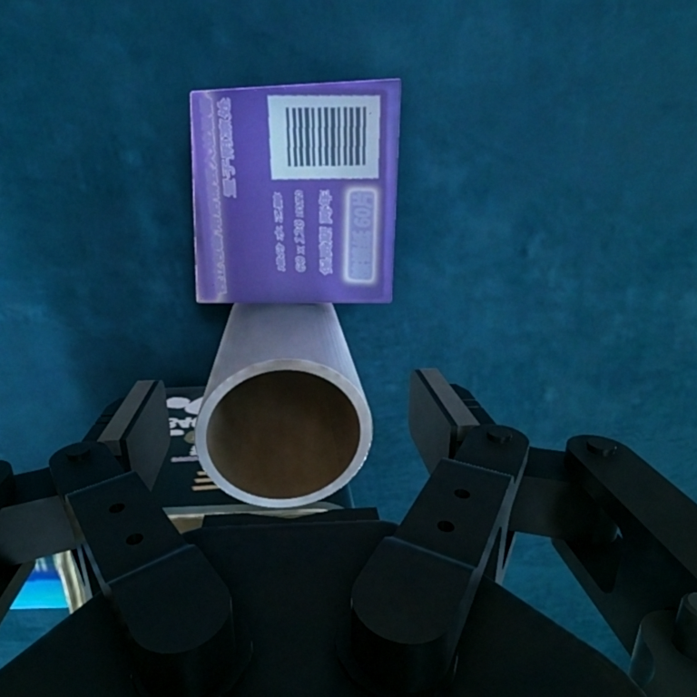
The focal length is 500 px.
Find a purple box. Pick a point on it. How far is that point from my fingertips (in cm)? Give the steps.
Where the fingertips would meet: at (288, 400), depth ≈ 15.5 cm
Purple box: at (260, 224), depth ≈ 16.2 cm
Forward = object depth - fingertip depth = 16.2 - 15.5 = 0.7 cm
Right of the fingertips ≈ -0.9 cm
Down from the fingertips ≈ -5.6 cm
Total distance = √(forward² + right² + down²) = √(0.7² + (-0.9)² + (-5.6)²) = 5.7 cm
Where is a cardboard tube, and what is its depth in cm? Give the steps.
Location: (278, 441)
Opposite edges: (283, 303), (283, 507)
Size in pixels = 507 - 303 = 204 px
Actual size ≈ 6.5 cm
Distance = focal length × actual size / size in pixels = 500 × 6.5 / 204 = 15.9 cm
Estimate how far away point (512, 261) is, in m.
0.21
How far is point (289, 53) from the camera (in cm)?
18.6
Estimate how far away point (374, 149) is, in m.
0.15
